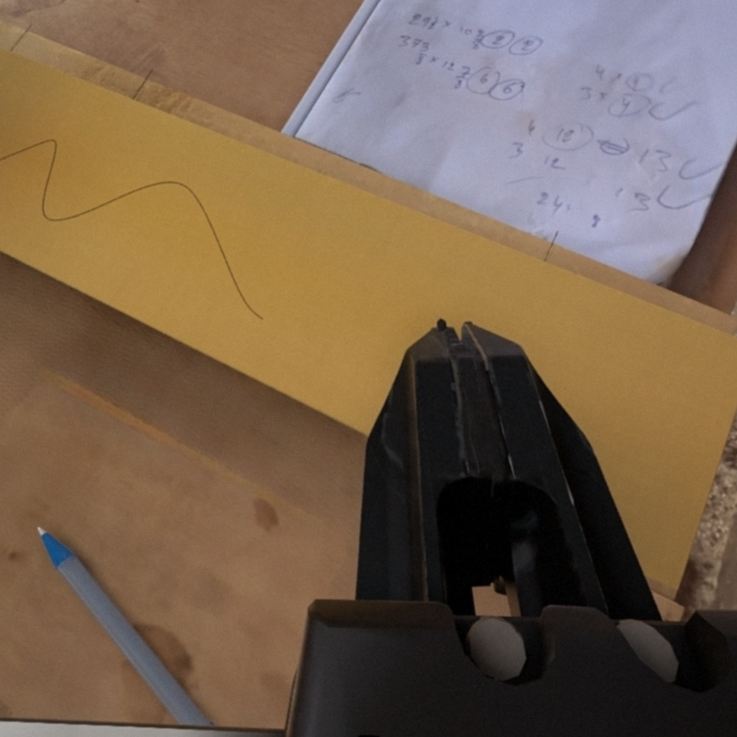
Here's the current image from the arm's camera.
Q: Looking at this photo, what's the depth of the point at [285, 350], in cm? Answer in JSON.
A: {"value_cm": 13.6}
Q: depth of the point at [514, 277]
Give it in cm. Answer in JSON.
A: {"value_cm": 13.2}
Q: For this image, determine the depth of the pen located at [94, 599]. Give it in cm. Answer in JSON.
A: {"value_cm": 18.3}
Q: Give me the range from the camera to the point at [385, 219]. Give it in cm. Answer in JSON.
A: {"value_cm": 14.0}
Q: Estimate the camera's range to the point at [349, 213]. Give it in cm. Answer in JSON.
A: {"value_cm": 14.1}
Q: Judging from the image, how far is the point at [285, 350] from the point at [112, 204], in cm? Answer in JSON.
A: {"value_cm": 8.0}
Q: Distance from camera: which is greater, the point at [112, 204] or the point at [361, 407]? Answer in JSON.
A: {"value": "point at [112, 204]"}
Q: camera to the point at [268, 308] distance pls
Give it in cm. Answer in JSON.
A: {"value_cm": 13.9}
